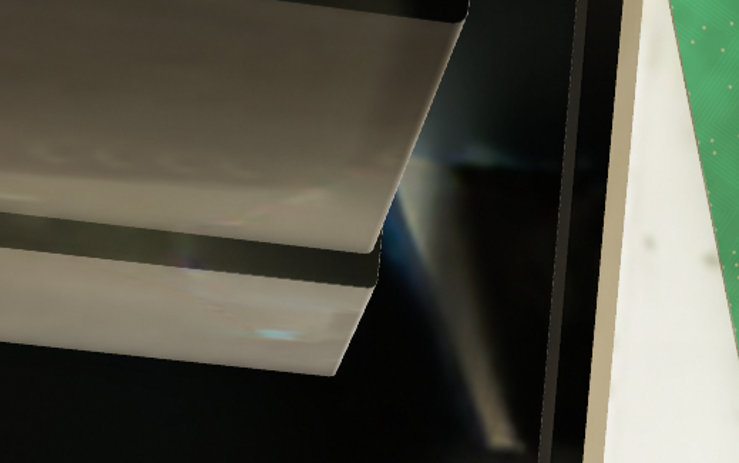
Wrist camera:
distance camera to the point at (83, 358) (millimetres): 638
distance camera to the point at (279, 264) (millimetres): 463
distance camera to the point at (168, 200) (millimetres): 426
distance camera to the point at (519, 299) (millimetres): 656
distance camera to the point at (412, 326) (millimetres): 651
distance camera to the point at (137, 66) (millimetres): 323
